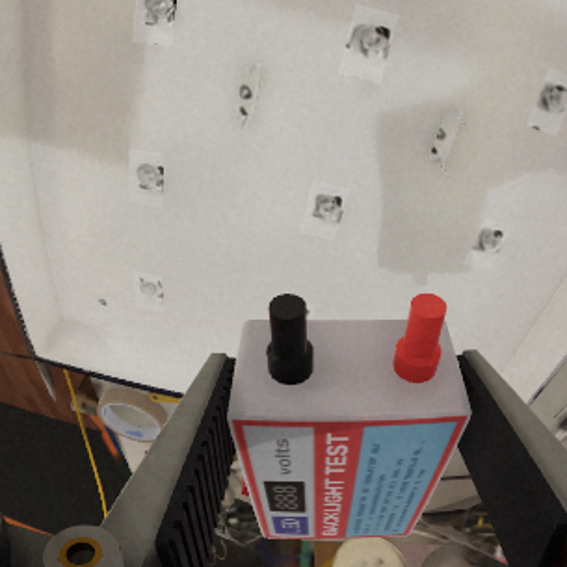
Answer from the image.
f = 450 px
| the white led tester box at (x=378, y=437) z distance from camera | 10 cm. |
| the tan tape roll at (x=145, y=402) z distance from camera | 49 cm. |
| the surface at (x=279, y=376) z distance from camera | 10 cm. |
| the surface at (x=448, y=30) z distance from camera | 22 cm. |
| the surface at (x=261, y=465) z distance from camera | 11 cm. |
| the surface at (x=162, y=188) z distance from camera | 31 cm. |
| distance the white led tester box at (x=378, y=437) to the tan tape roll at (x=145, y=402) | 44 cm. |
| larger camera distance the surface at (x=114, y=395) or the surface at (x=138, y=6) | The surface at (x=114, y=395). |
